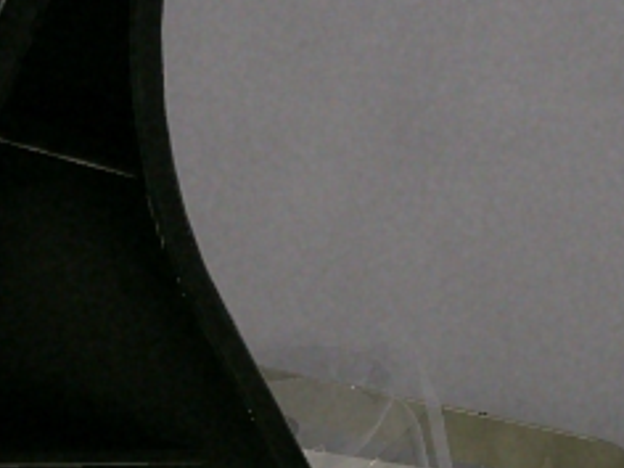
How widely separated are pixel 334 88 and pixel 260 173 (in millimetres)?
75

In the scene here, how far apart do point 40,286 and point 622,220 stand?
47.8cm

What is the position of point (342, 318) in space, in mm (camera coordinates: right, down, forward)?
(21, 54, 652)

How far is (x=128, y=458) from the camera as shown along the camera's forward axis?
14.6 cm

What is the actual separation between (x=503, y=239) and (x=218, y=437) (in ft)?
1.52

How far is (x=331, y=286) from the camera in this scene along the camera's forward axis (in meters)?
0.66

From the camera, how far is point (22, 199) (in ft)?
0.45

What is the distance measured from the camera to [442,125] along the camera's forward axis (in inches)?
24.24

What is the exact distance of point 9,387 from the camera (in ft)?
0.47

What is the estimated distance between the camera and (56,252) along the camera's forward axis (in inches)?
5.48

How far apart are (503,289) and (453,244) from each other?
4.2 cm

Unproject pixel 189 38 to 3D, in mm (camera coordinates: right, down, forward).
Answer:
(-80, -131, 696)

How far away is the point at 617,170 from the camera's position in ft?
1.86

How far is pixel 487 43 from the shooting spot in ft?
1.97

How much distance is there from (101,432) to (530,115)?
1.574 ft

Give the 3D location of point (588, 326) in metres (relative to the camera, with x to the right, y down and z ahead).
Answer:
(0.163, 0.056, 0.579)

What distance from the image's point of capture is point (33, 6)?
11.2cm
